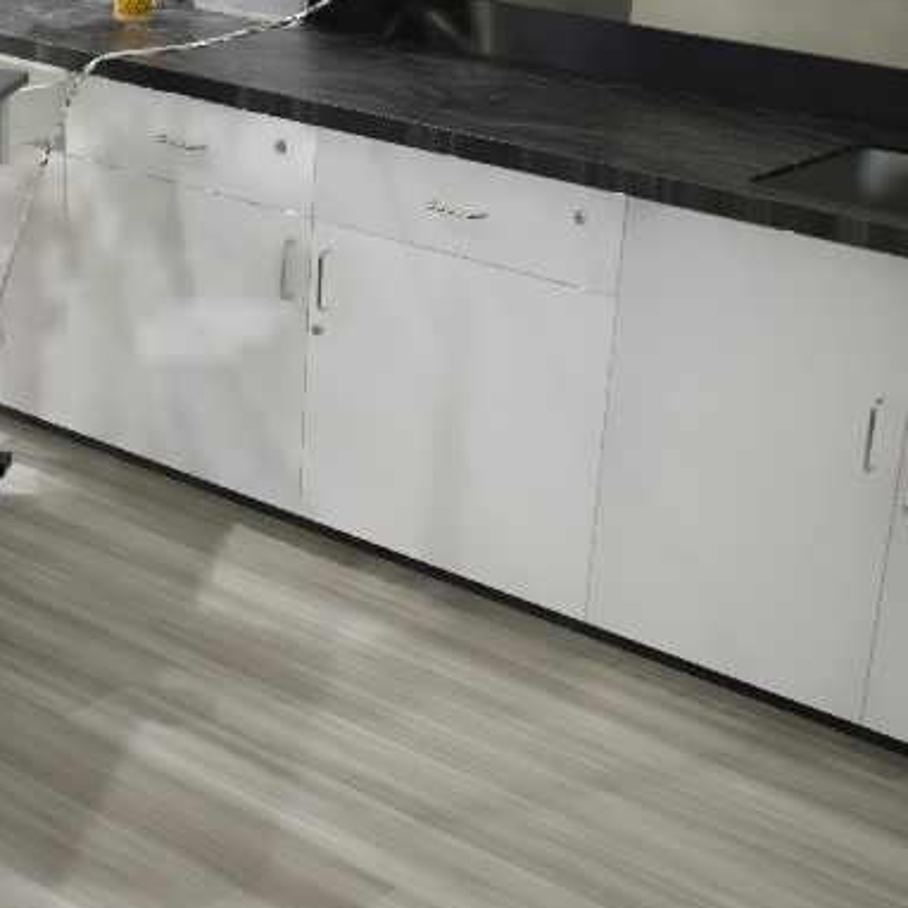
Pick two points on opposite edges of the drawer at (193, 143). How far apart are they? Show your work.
Actual span: about 16.1 cm
Endpoints: (185, 183), (204, 99)
Span in pixels = sqrt((204 - 185)^2 + (183 - 99)^2) = 86 px
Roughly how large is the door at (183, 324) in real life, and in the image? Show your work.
Actual span: about 54.5 cm
Endpoints: (177, 468), (190, 185)
Span in pixels = sqrt((190 - 177)^2 + (468 - 185)^2) = 283 px
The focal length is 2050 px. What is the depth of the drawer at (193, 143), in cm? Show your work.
Depth = focal length * actual span / span in pixels = 2050 * 16.1 / 86 = 383.8 cm
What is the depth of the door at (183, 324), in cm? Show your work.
Depth = focal length * actual span / span in pixels = 2050 * 54.5 / 283 = 394.8 cm
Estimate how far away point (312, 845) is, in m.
2.788
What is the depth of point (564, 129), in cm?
328.8
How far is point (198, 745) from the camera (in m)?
3.029
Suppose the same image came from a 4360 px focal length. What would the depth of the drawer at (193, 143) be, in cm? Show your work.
Depth = focal length * actual span / span in pixels = 4360 * 16.1 / 86 = 816.2 cm
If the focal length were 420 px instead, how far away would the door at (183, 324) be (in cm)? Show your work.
Depth = focal length * actual span / span in pixels = 420 * 54.5 / 283 = 80.9 cm
